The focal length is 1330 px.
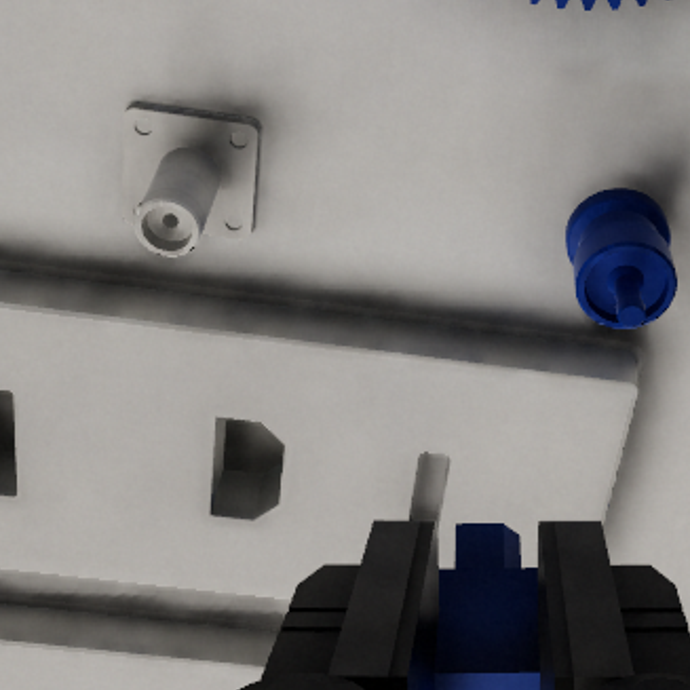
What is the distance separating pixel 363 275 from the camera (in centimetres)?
19.0

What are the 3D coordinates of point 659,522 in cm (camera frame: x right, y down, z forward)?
(5.1, 2.9, 21.0)

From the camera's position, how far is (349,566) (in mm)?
141

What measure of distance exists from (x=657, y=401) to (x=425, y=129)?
5.6 cm

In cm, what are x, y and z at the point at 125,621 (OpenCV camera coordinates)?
(-3.6, 4.6, 22.9)

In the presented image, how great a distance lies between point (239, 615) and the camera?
228 millimetres

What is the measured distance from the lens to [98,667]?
226 millimetres

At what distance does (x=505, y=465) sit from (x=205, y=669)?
0.213ft

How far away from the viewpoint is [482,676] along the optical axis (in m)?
0.141

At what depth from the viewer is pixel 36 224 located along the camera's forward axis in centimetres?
19.0

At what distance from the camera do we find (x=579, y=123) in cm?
17.4

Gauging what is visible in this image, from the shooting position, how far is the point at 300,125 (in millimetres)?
178

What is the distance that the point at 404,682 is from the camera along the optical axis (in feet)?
0.362

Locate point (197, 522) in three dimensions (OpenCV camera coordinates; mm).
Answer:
(-22, 27, 207)
